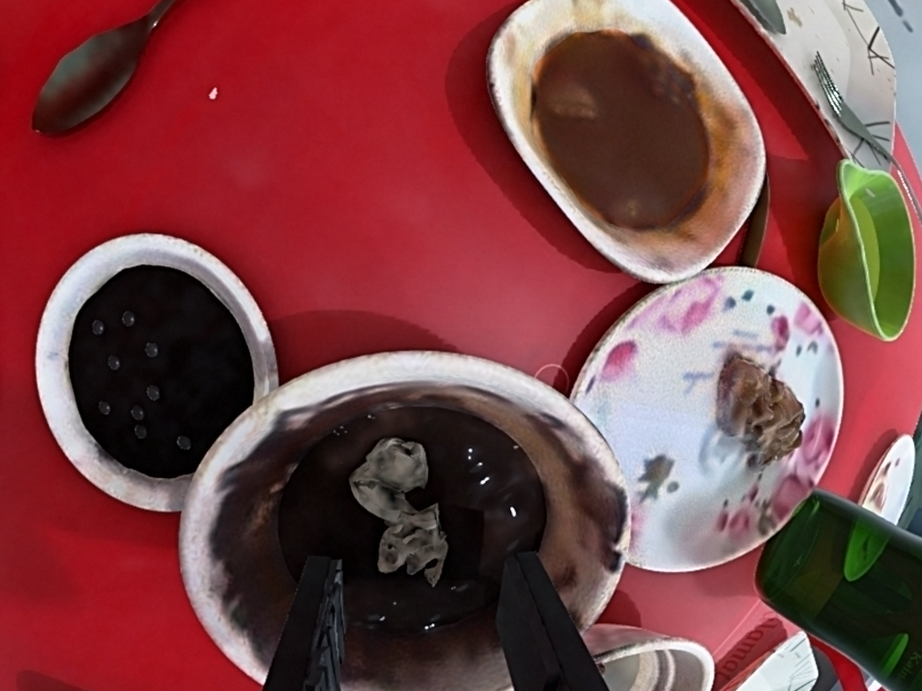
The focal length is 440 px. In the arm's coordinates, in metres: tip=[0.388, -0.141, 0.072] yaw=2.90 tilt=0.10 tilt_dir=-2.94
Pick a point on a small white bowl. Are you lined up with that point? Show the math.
Small white bowl: at (130, 383)
Where the gripper would land: (414, 561)
Error right in the picture ≈ -0.094 m
Error up in the picture ≈ 0.059 m
Picture right, in the arm's axes = (cos(yaw), sin(yaw)) = (cos(2.90), sin(2.90)) = (-0.971, 0.239)
Picture up, in the arm's axes = (-sin(yaw), cos(yaw)) = (-0.239, -0.971)
Move = error right × picture right + error up × picture up = -0.094 × (-0.971, 0.239) + 0.059 × (-0.239, -0.971) = (0.077, -0.080) m
New position = tip + move = (0.388, -0.141) + (0.077, -0.080) = (0.465, -0.221) m
Length of the move = √(0.077² + (-0.080)²) = 0.111 m
Lined up (within 0.02 m)? 0.111 ≥ 0.02, so no
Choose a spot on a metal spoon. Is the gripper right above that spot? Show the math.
Metal spoon: at (102, 53)
Where the gripper would land: (414, 561)
Error right in the picture ≈ -0.117 m
Error up in the picture ≈ 0.184 m
Picture right, in the arm's axes = (cos(yaw), sin(yaw)) = (cos(2.90), sin(2.90)) = (-0.971, 0.239)
Picture up, in the arm's axes = (-sin(yaw), cos(yaw)) = (-0.239, -0.971)
Move = error right × picture right + error up × picture up = -0.117 × (-0.971, 0.239) + 0.184 × (-0.239, -0.971) = (0.070, -0.207) m
New position = tip + move = (0.388, -0.141) + (0.070, -0.207) = (0.458, -0.348) m
Length of the move = √(0.070² + (-0.207)²) = 0.219 m
Lined up (within 0.02 m)? 0.219 ≥ 0.02, so no
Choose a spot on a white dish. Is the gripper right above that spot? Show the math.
White dish: at (573, 111)
Where the gripper would land: (414, 561)
Error right in the picture ≈ 0.059 m
Error up in the picture ≈ 0.154 m
Picture right, in the arm's axes = (cos(yaw), sin(yaw)) = (cos(2.90), sin(2.90)) = (-0.971, 0.239)
Picture up, in the arm's axes = (-sin(yaw), cos(yaw)) = (-0.239, -0.971)
Move = error right × picture right + error up × picture up = 0.059 × (-0.971, 0.239) + 0.154 × (-0.239, -0.971) = (-0.094, -0.135) m
New position = tip + move = (0.388, -0.141) + (-0.094, -0.135) = (0.294, -0.276) m
Length of the move = √((-0.094)² + (-0.135)²) = 0.165 m
Lined up (within 0.02 m)? 0.165 ≥ 0.02, so no
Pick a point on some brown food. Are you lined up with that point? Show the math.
Brown food: at (741, 410)
Where the gripper would land: (414, 561)
Error right in the picture ≈ 0.150 m
Error up in the picture ≈ 0.039 m
Picture right, in the arm's axes = (cos(yaw), sin(yaw)) = (cos(2.90), sin(2.90)) = (-0.971, 0.239)
Picture up, in the arm's axes = (-sin(yaw), cos(yaw)) = (-0.239, -0.971)
Move = error right × picture right + error up × picture up = 0.150 × (-0.971, 0.239) + 0.039 × (-0.239, -0.971) = (-0.155, -0.002) m
New position = tip + move = (0.388, -0.141) + (-0.155, -0.002) = (0.233, -0.143) m
Length of the move = √((-0.155)² + (-0.002)²) = 0.155 m
Lined up (within 0.02 m)? 0.155 ≥ 0.02, so no
